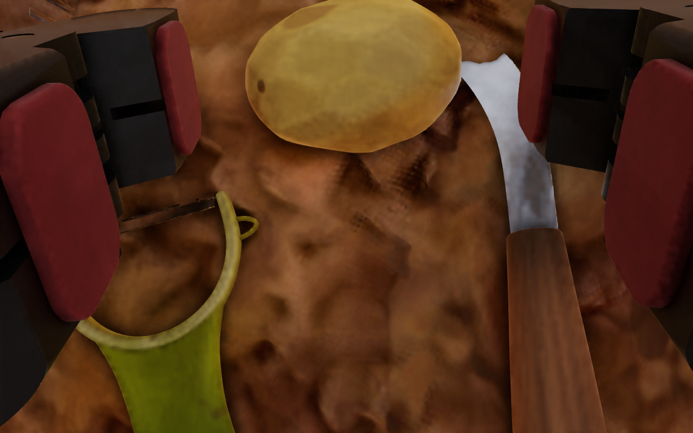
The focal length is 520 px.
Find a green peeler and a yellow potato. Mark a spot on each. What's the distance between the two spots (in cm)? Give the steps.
Green peeler: at (150, 374), depth ≈ 15.1 cm
Yellow potato: at (311, 67), depth ≈ 14.6 cm
Difference across the image ≈ 10.0 cm
Depth difference = 15.1 − 14.6 = 0.5 cm
Distance = √(difference across the image² + depth difference²) = √(10.0² + 0.5²) = 10.0 cm
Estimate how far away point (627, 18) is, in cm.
11.2
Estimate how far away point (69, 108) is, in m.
0.081
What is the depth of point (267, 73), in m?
0.152
